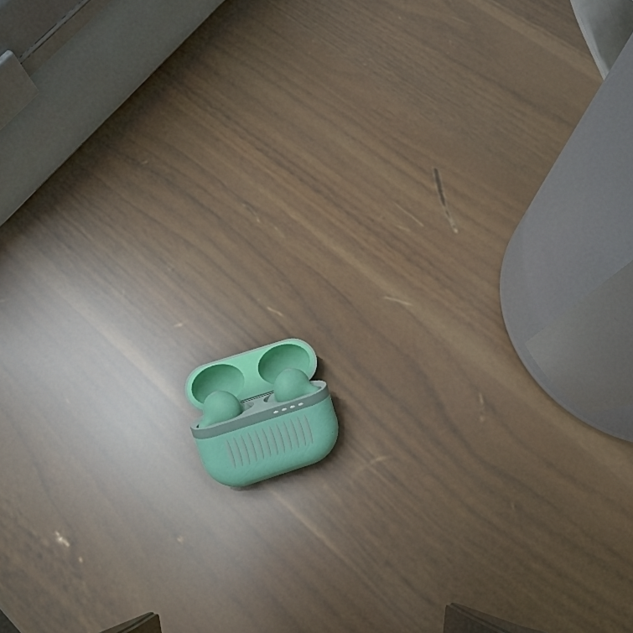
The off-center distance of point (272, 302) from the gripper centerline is 13 mm left.
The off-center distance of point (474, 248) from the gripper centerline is 89 mm right.
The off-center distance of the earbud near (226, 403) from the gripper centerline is 30 mm left.
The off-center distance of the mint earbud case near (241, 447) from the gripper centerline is 24 mm left.
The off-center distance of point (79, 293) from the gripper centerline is 107 mm left.
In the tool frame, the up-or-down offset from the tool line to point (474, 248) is 55 mm up.
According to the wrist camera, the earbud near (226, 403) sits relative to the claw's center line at 11 mm up.
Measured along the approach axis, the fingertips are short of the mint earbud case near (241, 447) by 86 mm.
